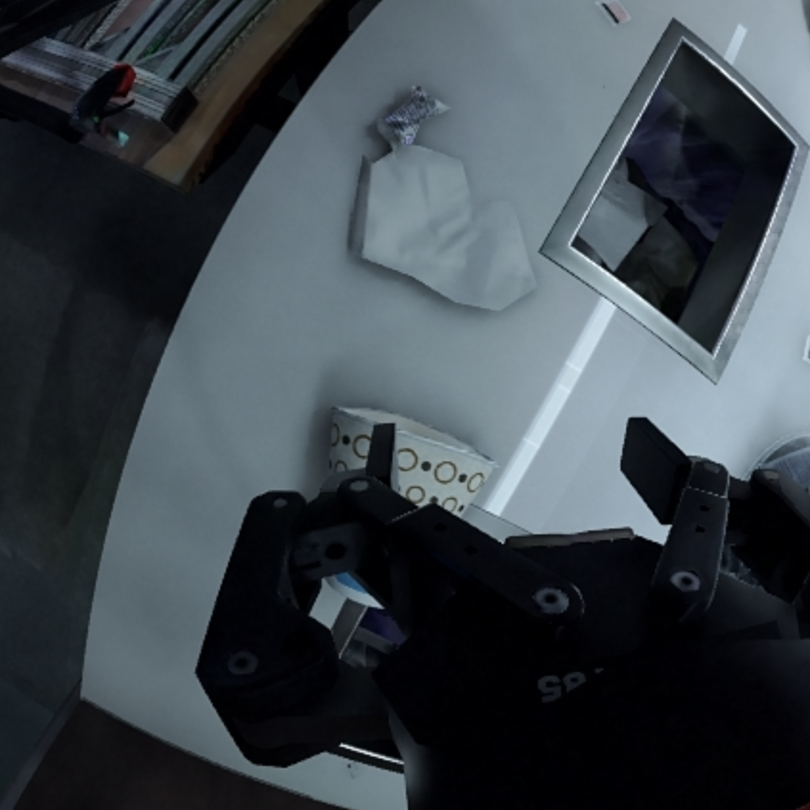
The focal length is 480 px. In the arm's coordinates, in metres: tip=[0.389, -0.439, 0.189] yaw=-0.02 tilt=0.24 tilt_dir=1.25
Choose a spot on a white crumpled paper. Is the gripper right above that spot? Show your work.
White crumpled paper: at (399, 215)
Going straight down, the gripper lands at: (446, 385)
Error right in the image ≈ -0.029 m
Error up in the image ≈ 0.115 m
Image right, in the arm's axes = (cos(yaw), sin(yaw)) = (cos(-0.02), sin(-0.02)) = (1.000, -0.020)
Image up, in the arm's axes = (-sin(yaw), cos(yaw)) = (0.020, 1.000)
Move = error right * image right + error up * image up = -0.029 * (1.000, -0.020) + 0.115 * (0.020, 1.000) = (-0.027, 0.116) m
New position = tip + move = (0.389, -0.439) + (-0.027, 0.116) = (0.362, -0.323) m
Length of the move = sqrt((-0.027)^2 + 0.116^2) = 0.119 m
Lined up (within 0.02 m)? 0.119 >= 0.02, so no
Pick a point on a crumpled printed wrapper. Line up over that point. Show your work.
Crumpled printed wrapper: at (397, 131)
Going straight down, the gripper lands at: (446, 385)
Error right in the image ≈ -0.031 m
Error up in the image ≈ 0.176 m
Image right, in the arm's axes = (cos(yaw), sin(yaw)) = (cos(-0.02), sin(-0.02)) = (1.000, -0.020)
Image up, in the arm's axes = (-sin(yaw), cos(yaw)) = (0.020, 1.000)
Move = error right * image right + error up * image up = -0.031 * (1.000, -0.020) + 0.176 * (0.020, 1.000) = (-0.027, 0.177) m
New position = tip + move = (0.389, -0.439) + (-0.027, 0.177) = (0.362, -0.262) m
Length of the move = sqrt((-0.027)^2 + 0.177^2) = 0.179 m
Lined up before the move (within 0.02 m)? 0.179 >= 0.02, so no
